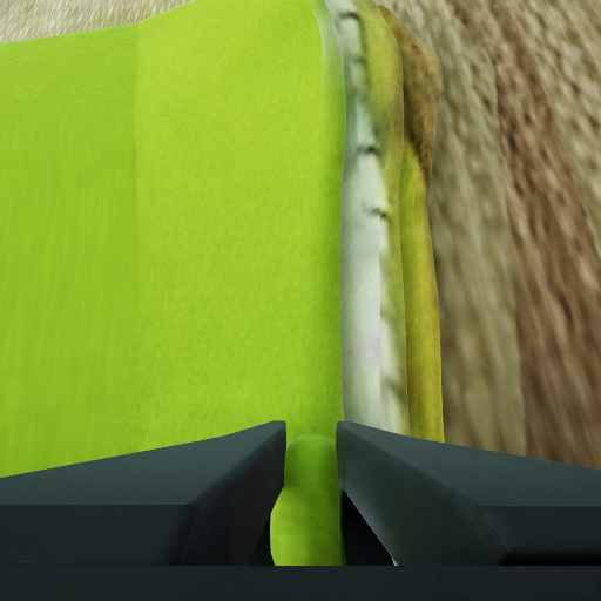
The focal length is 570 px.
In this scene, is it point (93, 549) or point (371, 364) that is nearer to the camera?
point (93, 549)

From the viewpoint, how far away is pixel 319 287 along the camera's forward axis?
0.14 m

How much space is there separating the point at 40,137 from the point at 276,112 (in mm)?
71

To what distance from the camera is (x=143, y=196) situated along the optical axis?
0.16m

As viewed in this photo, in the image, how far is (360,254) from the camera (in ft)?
0.49

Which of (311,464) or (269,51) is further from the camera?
(269,51)

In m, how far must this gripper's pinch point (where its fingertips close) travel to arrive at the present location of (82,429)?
0.05

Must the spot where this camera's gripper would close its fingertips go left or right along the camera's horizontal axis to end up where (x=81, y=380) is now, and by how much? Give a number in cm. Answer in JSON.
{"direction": "left", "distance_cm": 5.2}

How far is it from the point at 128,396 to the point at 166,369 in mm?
10

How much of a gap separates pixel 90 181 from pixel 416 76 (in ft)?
0.36

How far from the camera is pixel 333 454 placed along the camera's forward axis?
0.330ft

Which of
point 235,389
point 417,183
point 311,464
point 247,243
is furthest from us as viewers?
point 417,183

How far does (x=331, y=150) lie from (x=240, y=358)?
65mm

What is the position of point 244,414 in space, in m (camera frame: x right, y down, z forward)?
(-0.012, 0.024, 0.118)

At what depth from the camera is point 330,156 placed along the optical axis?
155 millimetres

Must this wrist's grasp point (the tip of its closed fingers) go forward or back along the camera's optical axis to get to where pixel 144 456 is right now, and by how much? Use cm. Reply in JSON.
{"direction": "back", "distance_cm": 5.4}

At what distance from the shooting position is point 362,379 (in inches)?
5.08

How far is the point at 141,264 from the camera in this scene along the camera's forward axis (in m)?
0.15

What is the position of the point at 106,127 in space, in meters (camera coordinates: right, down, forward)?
(-0.059, -0.053, 0.173)

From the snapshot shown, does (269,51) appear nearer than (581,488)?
No

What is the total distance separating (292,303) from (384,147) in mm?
60

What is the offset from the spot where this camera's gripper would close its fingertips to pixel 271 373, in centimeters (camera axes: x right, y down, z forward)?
(-0.8, -1.3, 1.7)

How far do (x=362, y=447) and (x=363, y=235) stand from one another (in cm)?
8.9

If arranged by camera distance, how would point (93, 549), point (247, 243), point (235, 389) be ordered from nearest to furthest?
1. point (93, 549)
2. point (235, 389)
3. point (247, 243)

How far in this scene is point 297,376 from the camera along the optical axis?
0.398 ft

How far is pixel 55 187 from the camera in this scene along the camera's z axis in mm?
161

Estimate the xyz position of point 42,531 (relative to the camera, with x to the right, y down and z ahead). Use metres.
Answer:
(-0.013, 0.012, 0.029)
